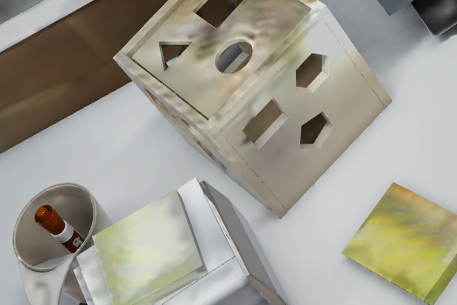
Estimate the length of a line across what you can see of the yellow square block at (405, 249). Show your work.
Real span ≈ 7.5 cm
Opposite edges: (388, 280), (433, 202)
Span in pixels = √((433 - 388)² + (280 - 202)²) = 90 px
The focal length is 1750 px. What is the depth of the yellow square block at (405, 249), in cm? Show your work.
Depth = focal length × real span / span in pixels = 1750 × 7.5 / 90 = 145.8 cm
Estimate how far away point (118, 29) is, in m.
1.61
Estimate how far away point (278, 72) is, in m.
1.41
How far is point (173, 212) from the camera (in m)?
1.35
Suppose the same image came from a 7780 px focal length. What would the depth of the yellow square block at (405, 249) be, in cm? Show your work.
Depth = focal length × real span / span in pixels = 7780 × 7.5 / 90 = 648.3 cm
